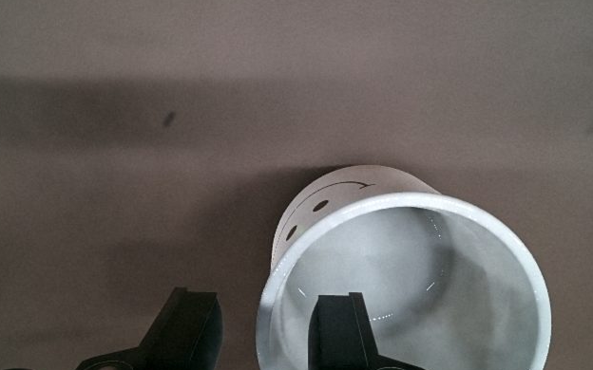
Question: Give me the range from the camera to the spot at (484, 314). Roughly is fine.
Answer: 20 cm

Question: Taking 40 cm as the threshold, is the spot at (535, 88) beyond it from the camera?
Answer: no

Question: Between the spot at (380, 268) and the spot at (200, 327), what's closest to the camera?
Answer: the spot at (200, 327)

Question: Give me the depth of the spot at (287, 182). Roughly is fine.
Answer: 24 cm

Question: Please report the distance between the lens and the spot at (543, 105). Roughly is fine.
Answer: 24 cm

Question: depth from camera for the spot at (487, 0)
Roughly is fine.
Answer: 23 cm

